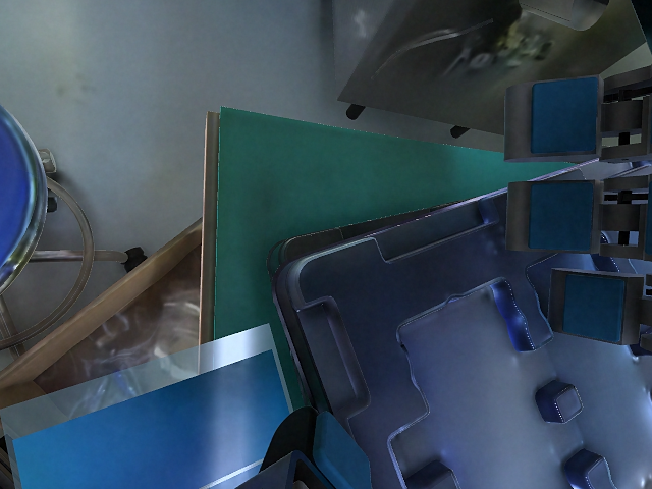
<question>Camera-to-clear backing sheet seen at (202, 359) range?
A) 3 inches
B) 7 inches</question>
<answer>B</answer>
<question>Find the distance between the spot at pixel (446, 255) and the camera.
A) 8 inches
B) 6 inches</question>
<answer>B</answer>
<question>What is the distance between the camera and the blue round stool seen at (11, 200)?
A) 17 inches
B) 30 inches
C) 9 inches</question>
<answer>A</answer>
<question>What depth would a depth sensor at the camera report for the spot at pixel (167, 482)?
A) 6 inches
B) 9 inches</question>
<answer>A</answer>
<question>how far away is the spot at pixel (73, 342) from the camera in this shot
A) 48 inches
B) 24 inches
C) 12 inches
D) 97 inches</question>
<answer>B</answer>
<question>Can you measure the spot at pixel (644, 92) to the clear backing sheet seen at (202, 359)?
A) 11 inches
B) 16 inches
C) 7 inches
D) 5 inches</question>
<answer>C</answer>
<question>How far away from the viewer does the spot at pixel (133, 451) sit?
A) 17 inches
B) 4 inches
C) 6 inches
D) 10 inches</question>
<answer>C</answer>
<question>Next: the spot at pixel (644, 92) or the spot at pixel (62, 456), which is closer to the camera?
A) the spot at pixel (644, 92)
B) the spot at pixel (62, 456)</question>
<answer>A</answer>
